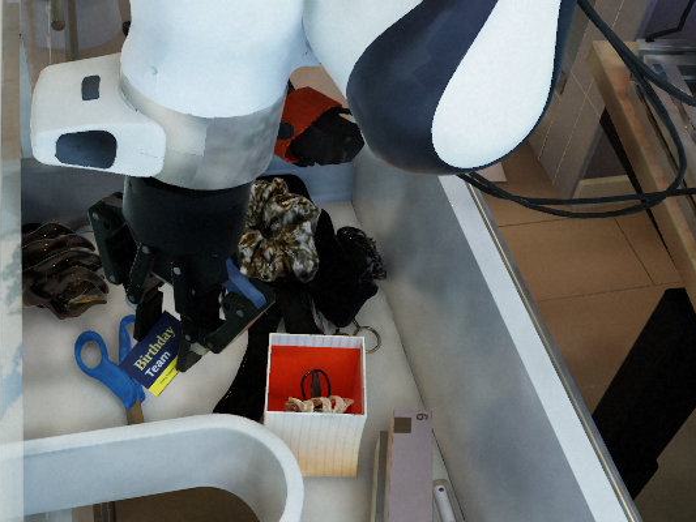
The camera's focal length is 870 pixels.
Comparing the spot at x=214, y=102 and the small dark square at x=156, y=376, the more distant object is the small dark square at x=156, y=376.
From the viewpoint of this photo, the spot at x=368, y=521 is 664 millimeters away.
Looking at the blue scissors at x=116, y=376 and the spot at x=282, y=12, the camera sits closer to the spot at x=282, y=12.
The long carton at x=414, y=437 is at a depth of 636 millimeters.
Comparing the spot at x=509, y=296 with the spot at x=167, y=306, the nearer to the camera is the spot at x=509, y=296.
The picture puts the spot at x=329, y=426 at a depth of 630 millimeters.
